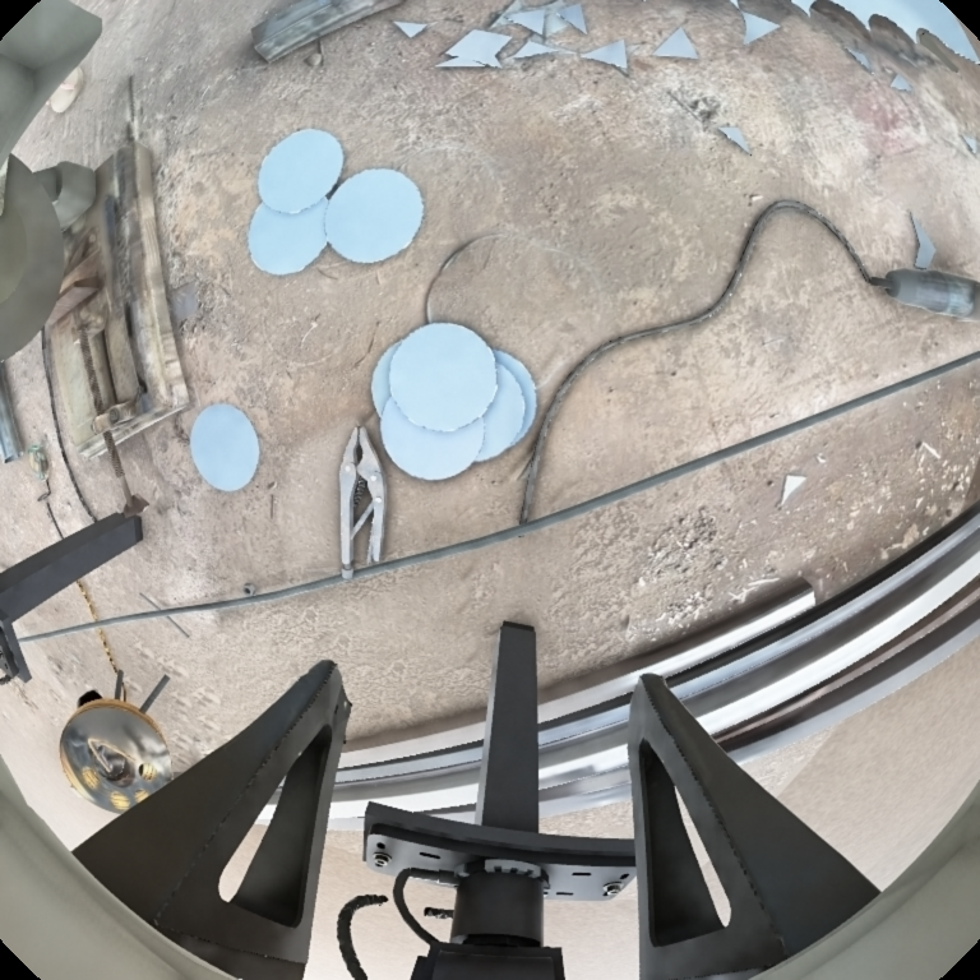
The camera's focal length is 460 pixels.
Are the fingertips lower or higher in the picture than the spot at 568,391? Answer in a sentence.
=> In the picture, the fingertips appear lower than the spot at 568,391.
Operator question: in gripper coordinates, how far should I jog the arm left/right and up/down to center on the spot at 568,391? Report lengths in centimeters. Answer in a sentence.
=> To line the gripper up with the spot at 568,391 in its own frame, it should move 7 cm to the right and 6 cm down.
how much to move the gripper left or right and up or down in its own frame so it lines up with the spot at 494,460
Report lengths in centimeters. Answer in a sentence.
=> The alignment correction needed for the spot at 494,460 in gripper coordinates is 1 cm to the left and 14 cm down.
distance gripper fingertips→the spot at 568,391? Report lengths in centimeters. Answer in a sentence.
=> The separation between the fingertips and the spot at 568,391 measures 42 cm.
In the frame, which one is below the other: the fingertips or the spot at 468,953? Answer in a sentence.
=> In the frame, the spot at 468,953 is below the fingertips.
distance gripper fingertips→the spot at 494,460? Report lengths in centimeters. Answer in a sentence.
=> The separation between the fingertips and the spot at 494,460 measures 42 cm.
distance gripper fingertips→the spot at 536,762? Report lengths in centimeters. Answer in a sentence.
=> The separation between the fingertips and the spot at 536,762 measures 32 cm.
